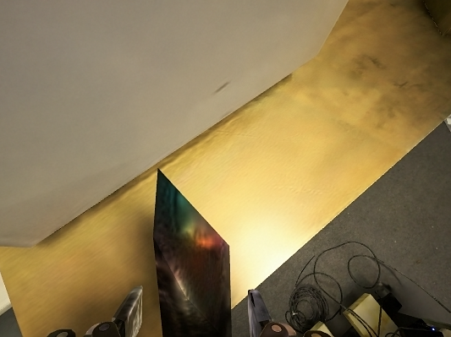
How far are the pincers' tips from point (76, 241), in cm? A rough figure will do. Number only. 15
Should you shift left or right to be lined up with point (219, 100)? right
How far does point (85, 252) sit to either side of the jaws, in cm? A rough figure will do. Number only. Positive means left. 12
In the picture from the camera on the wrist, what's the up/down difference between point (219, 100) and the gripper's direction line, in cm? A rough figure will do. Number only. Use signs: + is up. 16
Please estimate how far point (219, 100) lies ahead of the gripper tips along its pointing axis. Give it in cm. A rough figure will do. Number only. 4
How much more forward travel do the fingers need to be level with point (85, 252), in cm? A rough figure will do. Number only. 6
